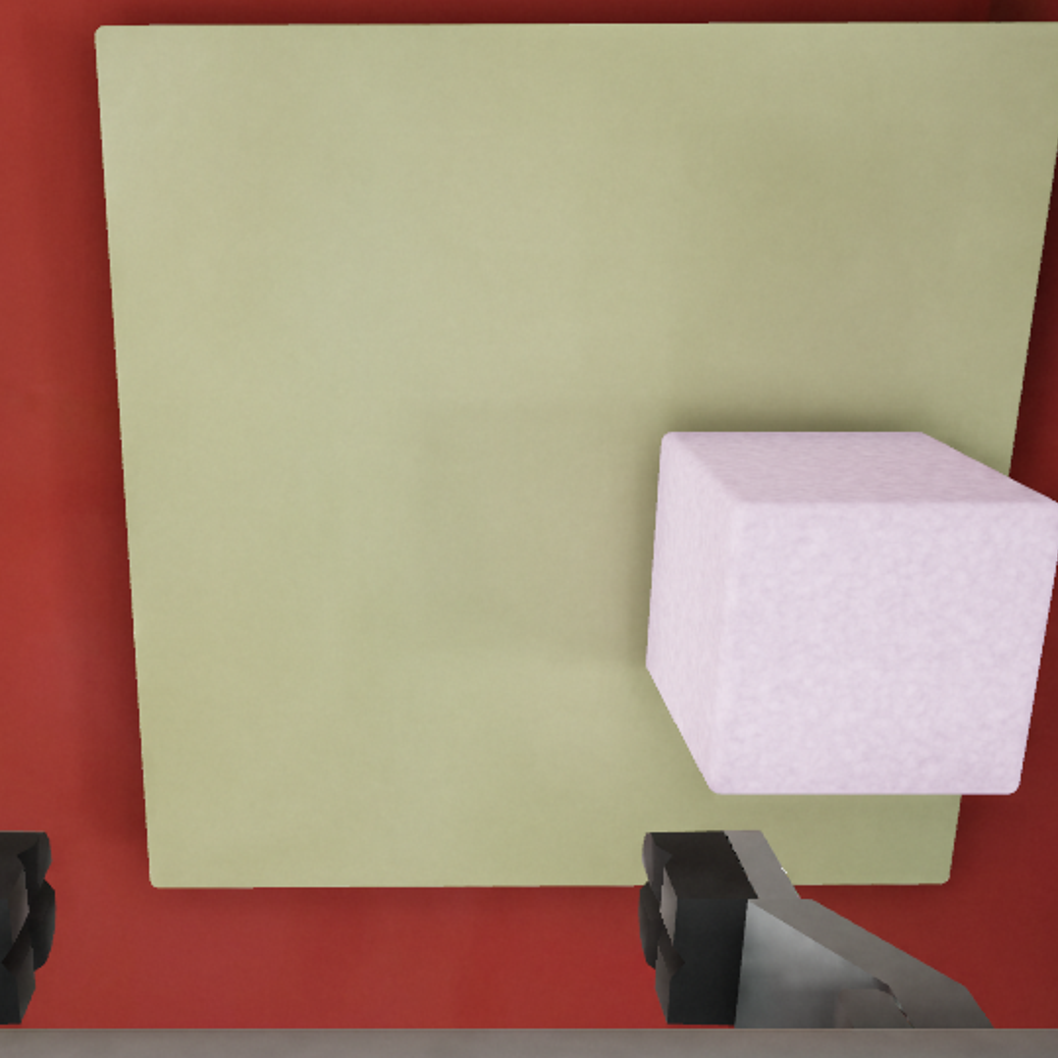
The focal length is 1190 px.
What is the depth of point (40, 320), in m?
0.28
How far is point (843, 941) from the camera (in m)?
0.13
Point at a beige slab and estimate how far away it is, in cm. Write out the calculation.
Pixel: (322, 377)
Edge pixels: (584, 23), (587, 884)
Apparent span = sqrt((587 - 584)^2 + (884 - 23)^2) = 861 px
True span: about 20.1 cm
Distance = focal length * true span / apparent span = 1190 * 20.1 / 861 = 27.8 cm
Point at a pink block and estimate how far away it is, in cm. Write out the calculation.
Pixel: (817, 644)
Edge pixels: (649, 612), (1048, 612)
Apparent span = 1048 - 649 = 399 px
True span: about 7.8 cm
Distance = focal length * true span / apparent span = 1190 * 7.8 / 399 = 23.3 cm
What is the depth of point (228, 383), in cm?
26.2
